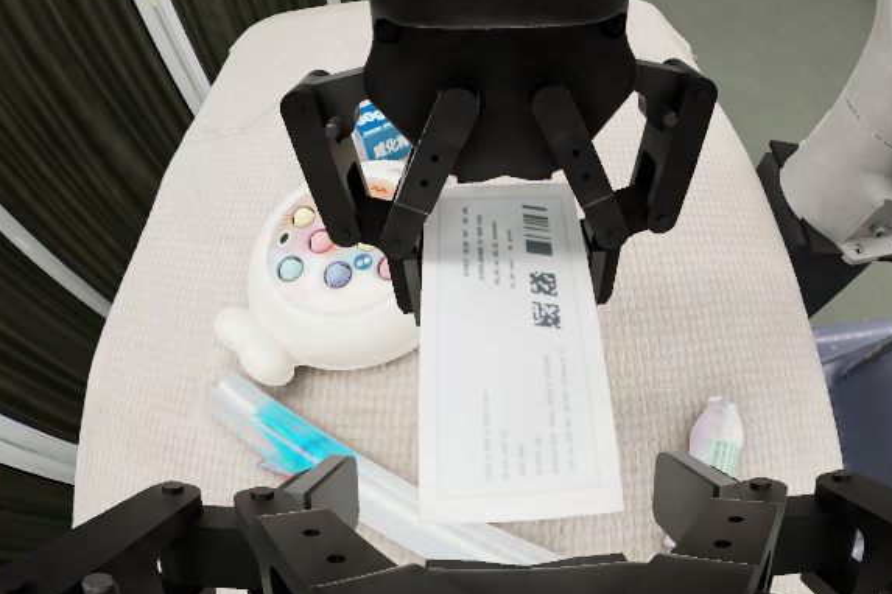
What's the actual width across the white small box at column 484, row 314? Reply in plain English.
The white small box at column 484, row 314: about 2.4 inches.

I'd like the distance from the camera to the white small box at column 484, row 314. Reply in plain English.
Roughly 6.2 inches.

